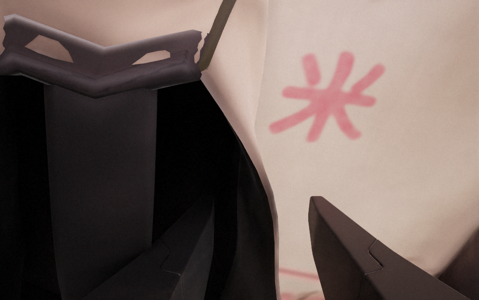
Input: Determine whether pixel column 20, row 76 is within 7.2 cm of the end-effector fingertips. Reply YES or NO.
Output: NO
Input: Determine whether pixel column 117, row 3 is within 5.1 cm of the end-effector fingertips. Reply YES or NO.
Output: NO
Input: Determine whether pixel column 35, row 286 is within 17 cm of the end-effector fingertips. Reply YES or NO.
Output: NO
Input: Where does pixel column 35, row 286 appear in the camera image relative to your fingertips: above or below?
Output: below
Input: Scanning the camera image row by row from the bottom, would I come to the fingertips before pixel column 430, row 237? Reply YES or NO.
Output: NO
